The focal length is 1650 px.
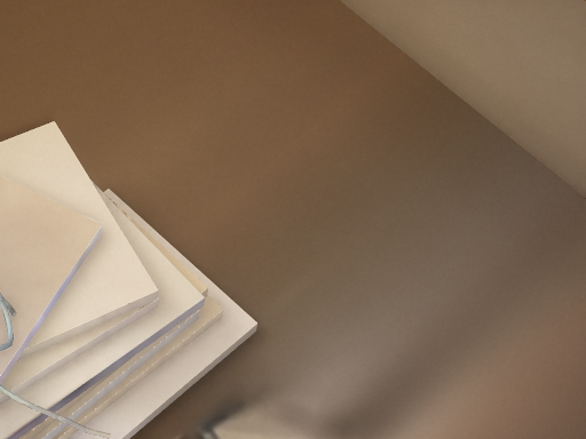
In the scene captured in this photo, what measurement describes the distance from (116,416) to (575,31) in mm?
702

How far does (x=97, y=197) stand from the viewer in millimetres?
1802

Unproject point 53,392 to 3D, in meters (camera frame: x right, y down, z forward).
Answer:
(-0.248, 0.179, 1.709)

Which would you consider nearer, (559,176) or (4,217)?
(4,217)

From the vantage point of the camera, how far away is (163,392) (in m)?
1.806

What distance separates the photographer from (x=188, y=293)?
1.792 meters

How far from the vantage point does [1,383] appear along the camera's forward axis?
1667 mm

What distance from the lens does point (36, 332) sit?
1.702 meters

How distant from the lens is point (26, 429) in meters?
1.695

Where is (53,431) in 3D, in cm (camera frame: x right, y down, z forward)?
(-25.1, 22.2, 173.0)

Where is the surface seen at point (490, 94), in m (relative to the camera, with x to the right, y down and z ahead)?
(0.256, -0.163, 2.142)

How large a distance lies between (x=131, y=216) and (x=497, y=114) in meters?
0.528

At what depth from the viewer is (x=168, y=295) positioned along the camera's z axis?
5.865 feet

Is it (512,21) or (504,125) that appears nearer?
(512,21)

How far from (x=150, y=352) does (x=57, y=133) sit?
268 millimetres

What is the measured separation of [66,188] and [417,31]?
59.4 centimetres

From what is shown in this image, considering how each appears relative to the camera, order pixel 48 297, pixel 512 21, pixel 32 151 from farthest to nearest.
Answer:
pixel 512 21, pixel 32 151, pixel 48 297

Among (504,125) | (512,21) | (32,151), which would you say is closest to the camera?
(32,151)

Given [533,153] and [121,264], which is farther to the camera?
[533,153]

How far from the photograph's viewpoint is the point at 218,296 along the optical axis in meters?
1.880

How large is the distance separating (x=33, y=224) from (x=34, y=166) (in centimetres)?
9.0

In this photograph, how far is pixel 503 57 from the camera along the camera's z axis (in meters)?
2.079

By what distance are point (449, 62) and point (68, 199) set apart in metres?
0.610
